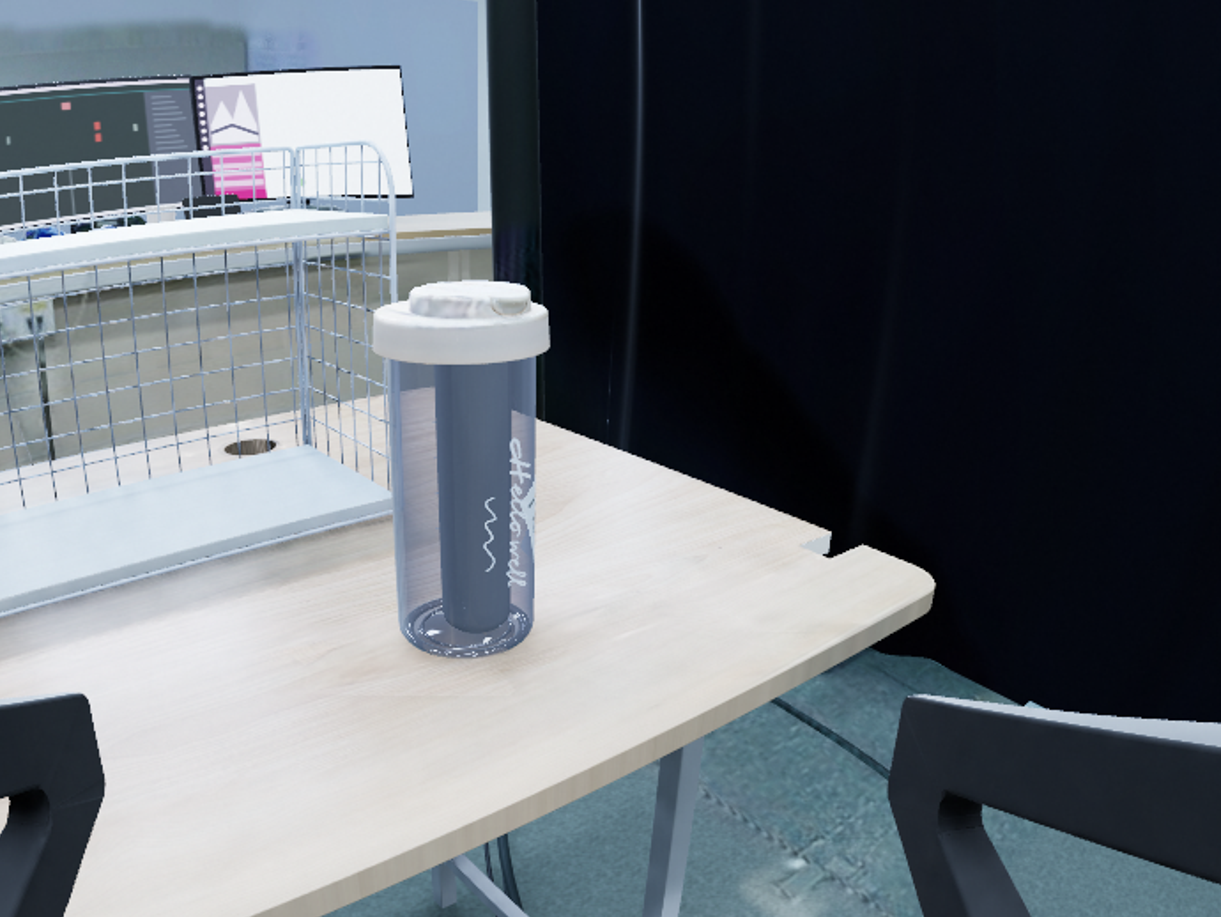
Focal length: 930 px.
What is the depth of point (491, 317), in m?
0.397
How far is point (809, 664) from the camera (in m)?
0.466
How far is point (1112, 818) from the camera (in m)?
0.062
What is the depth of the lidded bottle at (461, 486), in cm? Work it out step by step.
Real size ≈ 18.1 cm
Edge pixels: (461, 281), (461, 658)
Apparent size = 658 - 281 = 377 px
Distance from the camera = focal length × real size / apparent size = 930 × 18.1 / 377 = 44.6 cm
